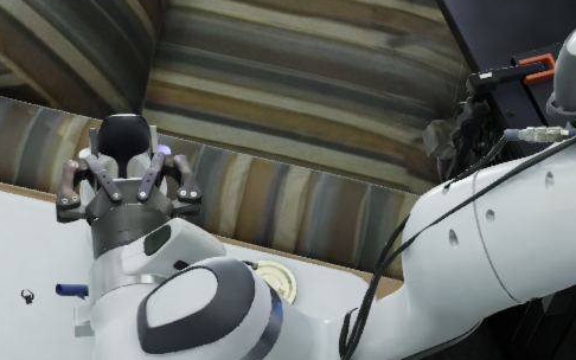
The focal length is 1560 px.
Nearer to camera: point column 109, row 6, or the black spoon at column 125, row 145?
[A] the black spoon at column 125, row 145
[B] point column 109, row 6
A
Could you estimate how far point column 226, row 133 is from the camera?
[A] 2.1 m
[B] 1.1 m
A
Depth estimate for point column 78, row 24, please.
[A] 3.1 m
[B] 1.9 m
B
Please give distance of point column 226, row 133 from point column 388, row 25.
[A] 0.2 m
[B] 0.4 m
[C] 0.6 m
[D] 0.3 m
D
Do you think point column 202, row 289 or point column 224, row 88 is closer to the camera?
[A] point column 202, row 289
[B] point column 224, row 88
A
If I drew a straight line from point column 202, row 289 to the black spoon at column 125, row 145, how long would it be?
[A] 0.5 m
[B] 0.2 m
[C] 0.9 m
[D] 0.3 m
D
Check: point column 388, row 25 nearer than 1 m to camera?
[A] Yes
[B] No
B
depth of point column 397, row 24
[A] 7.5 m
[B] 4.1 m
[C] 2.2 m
C
